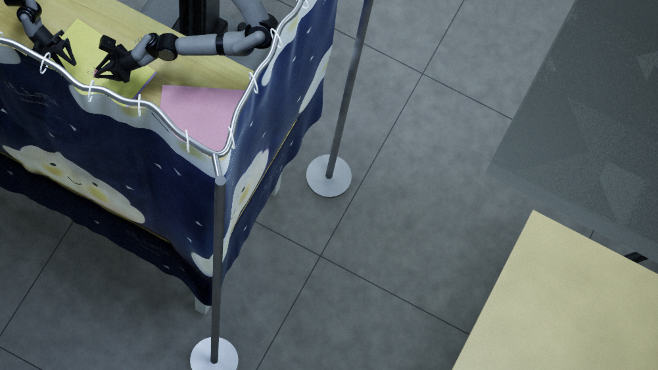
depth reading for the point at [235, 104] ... 4.3 m
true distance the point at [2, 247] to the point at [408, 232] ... 1.4 m
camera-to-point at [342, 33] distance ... 5.3 m
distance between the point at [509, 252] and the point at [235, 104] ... 1.2 m
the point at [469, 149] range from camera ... 5.2 m
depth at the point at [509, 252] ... 5.0 m
